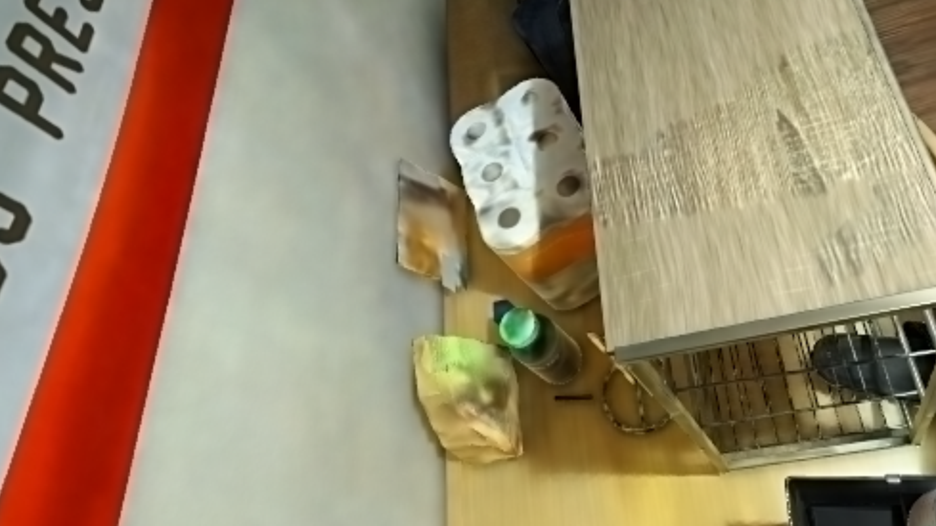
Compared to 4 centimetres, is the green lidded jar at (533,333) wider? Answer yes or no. Yes.
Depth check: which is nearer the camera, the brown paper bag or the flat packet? The brown paper bag.
